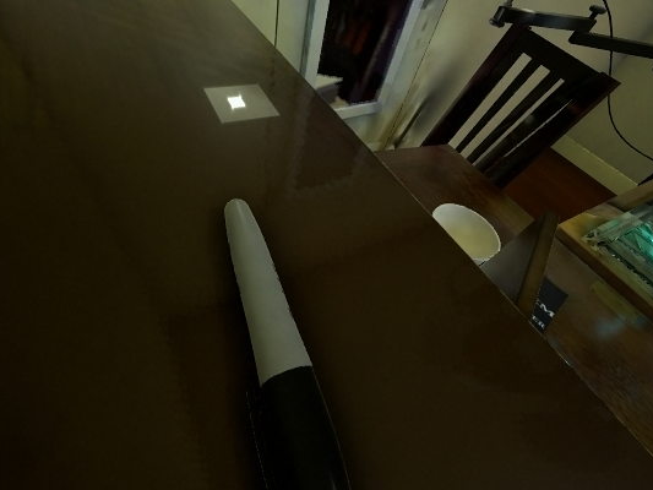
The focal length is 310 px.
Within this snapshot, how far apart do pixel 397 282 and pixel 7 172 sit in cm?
19.8

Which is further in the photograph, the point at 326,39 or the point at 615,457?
the point at 326,39

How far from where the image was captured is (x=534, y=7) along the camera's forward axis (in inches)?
49.74

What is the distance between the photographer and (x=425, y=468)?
0.349 ft

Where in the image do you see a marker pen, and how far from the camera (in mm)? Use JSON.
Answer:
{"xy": [268, 324], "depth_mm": 105}

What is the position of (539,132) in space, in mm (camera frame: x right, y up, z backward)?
(562, 298, -860)

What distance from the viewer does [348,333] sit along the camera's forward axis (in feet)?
0.42

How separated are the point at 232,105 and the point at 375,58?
98.5 cm

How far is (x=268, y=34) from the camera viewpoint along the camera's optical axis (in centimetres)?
79.7

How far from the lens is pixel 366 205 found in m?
0.18

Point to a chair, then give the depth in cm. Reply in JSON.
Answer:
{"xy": [591, 87], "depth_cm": 76.9}

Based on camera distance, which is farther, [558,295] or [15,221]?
[558,295]

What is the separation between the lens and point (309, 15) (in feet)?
2.66

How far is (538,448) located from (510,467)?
0.01 metres

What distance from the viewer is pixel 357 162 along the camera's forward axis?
198 millimetres

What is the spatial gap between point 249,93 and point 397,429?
224mm

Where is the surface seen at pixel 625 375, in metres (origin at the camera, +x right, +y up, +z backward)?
(0.429, -0.189, -0.477)

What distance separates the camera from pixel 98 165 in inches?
6.01

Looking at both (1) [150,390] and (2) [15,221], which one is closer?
(1) [150,390]
